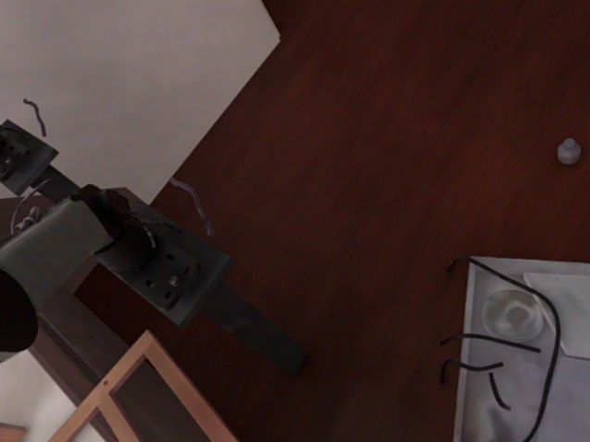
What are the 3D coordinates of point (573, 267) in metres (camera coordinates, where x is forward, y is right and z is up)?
(0.876, 0.477, -0.080)

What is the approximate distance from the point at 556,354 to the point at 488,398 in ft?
0.444

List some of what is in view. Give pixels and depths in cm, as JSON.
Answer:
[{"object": "black cord", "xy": [539, 419], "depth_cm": 79.5}, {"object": "pale flat square panel", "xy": [584, 325], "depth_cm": 84.1}]

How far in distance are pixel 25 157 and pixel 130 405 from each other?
1.518ft

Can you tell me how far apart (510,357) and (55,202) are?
0.911m

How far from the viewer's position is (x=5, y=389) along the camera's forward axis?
692 millimetres

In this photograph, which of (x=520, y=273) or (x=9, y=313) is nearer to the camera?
(x=9, y=313)

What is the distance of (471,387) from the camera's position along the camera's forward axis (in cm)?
89.7

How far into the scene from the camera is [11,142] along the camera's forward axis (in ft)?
3.050

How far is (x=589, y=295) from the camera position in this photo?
85.9 cm

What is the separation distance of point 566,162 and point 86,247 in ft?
3.016

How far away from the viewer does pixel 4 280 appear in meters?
0.333

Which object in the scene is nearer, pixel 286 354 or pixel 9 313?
pixel 9 313

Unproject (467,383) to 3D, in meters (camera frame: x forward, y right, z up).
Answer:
(0.902, 0.304, -0.286)

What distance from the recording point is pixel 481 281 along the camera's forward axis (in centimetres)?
97.8

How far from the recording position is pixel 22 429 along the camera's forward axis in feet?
2.086

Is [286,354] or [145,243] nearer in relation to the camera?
[145,243]

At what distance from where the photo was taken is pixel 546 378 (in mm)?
824
